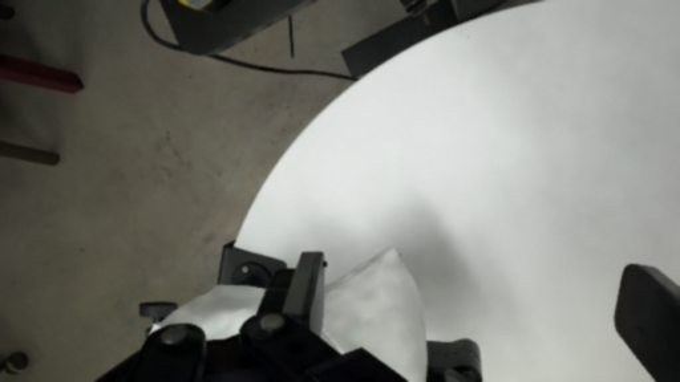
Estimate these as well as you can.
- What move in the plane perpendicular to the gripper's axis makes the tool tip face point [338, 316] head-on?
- Left: 0.052m; down: 0.158m
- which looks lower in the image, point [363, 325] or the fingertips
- Point [363, 325]
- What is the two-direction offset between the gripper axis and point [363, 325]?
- Left: 0.031m; down: 0.159m
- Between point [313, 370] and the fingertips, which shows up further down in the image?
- Point [313, 370]
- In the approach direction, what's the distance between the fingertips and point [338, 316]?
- 0.232m
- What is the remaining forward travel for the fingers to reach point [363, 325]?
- 0.220m
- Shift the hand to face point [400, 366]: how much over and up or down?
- Left: 0.003m; down: 0.167m
